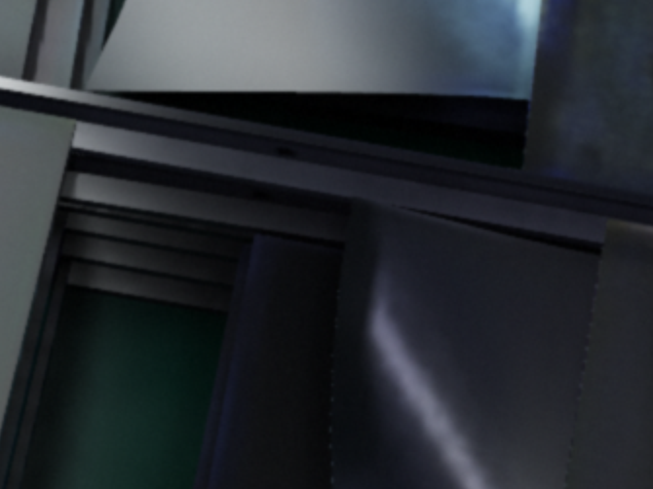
Range to the point at (117, 176)?
about 0.437m
Determine the distance from the point at (47, 55) to the point at (322, 357).
about 0.070m
How far is the point at (630, 250) from the point at (117, 176)?
about 0.069m
Would you say the point at (299, 221) lies more than 0.29m from where the camera is? Return a boolean.
true
Depth reading at the point at (47, 55)?
about 0.468m
What's the 3D distance the point at (299, 221) to the point at (326, 363)?
about 0.021m
What's the camera's distance to the point at (394, 328)?
about 0.420m
How far is the point at (322, 357) from me, looking through this camera?
about 0.428m
